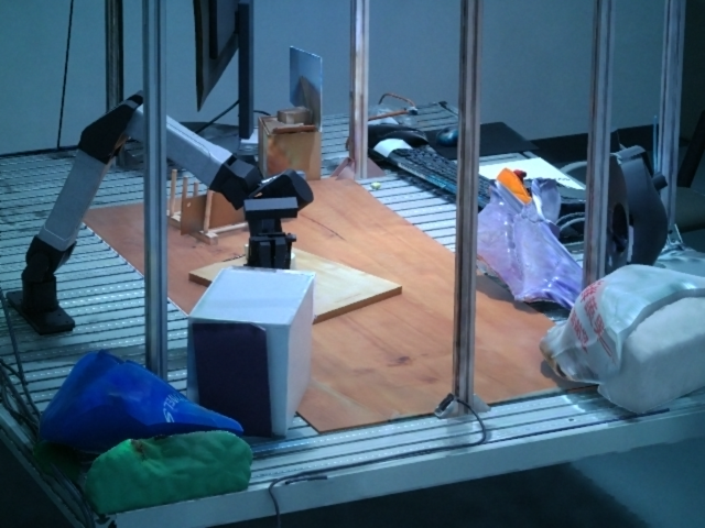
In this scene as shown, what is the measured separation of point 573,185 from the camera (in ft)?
19.136

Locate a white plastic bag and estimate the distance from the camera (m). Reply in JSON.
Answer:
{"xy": [630, 323], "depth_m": 4.616}

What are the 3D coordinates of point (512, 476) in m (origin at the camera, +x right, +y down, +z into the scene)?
(0.358, 0.476, 6.259)

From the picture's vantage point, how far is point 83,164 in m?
4.929

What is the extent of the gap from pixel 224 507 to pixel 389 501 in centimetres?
178.5

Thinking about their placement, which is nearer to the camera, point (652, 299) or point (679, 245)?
point (652, 299)

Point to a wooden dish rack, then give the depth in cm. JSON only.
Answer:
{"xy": [208, 237], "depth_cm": 544.1}

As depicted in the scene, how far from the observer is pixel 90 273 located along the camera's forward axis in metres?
5.306

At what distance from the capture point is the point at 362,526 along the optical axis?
600.7 centimetres

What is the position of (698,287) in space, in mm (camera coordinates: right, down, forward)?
(592, 40, 4788)

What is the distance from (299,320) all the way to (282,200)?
0.269 m

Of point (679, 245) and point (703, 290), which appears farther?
point (679, 245)

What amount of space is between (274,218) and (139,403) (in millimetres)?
529

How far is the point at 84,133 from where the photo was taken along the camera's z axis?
16.048 feet

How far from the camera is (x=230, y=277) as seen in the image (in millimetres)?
4720

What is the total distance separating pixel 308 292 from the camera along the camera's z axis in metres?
4.696

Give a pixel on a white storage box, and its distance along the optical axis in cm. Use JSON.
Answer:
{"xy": [255, 287], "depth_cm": 467.6}

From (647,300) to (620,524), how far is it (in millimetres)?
1423

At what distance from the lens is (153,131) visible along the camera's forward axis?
447.5 cm

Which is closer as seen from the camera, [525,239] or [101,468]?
[101,468]
